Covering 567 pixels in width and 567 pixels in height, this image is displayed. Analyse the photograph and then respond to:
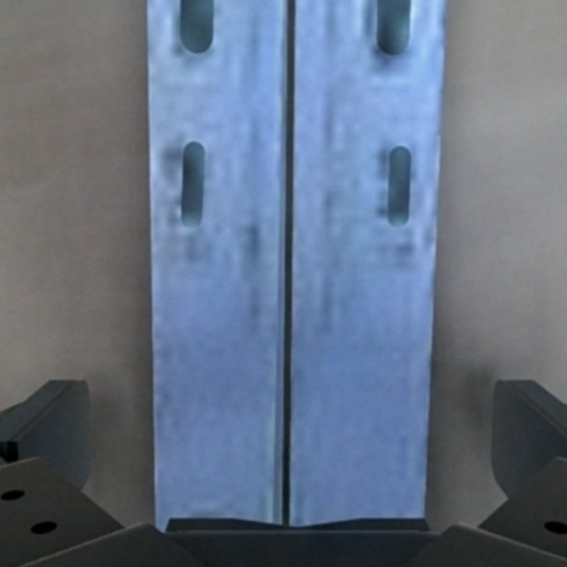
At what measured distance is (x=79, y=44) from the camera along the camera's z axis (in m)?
0.15

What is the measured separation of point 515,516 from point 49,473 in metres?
0.05

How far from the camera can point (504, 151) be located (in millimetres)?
155

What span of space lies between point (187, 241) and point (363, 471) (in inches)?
2.47

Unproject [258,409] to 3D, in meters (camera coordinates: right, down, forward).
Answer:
(-0.005, 0.027, 0.143)

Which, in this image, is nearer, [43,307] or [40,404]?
[40,404]

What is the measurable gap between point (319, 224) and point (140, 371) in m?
0.06

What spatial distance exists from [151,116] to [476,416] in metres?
0.10

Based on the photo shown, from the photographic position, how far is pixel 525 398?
0.12 meters

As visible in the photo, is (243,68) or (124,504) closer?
(243,68)

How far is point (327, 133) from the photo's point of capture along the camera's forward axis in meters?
0.14

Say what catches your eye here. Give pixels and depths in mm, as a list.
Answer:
- folded laptop stand (369, 7): 131 mm

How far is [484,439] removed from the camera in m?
0.17

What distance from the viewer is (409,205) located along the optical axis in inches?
5.39

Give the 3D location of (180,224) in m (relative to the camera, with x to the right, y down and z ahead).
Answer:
(-0.021, -0.012, 0.138)

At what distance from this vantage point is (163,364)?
14.2 cm

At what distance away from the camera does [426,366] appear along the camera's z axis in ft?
0.47

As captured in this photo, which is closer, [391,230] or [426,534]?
[426,534]
